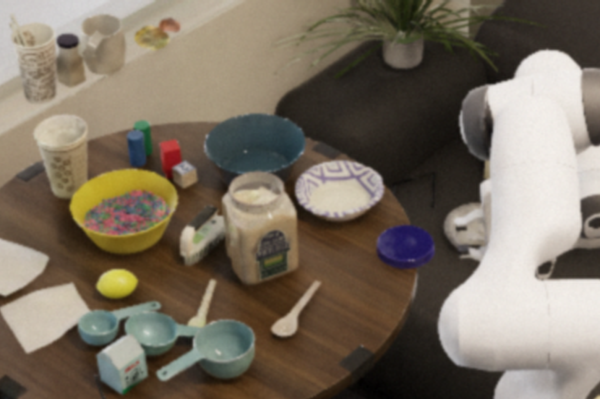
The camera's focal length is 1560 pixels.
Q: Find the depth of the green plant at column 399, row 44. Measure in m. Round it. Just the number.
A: 3.7
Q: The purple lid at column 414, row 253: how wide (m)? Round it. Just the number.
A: 0.1
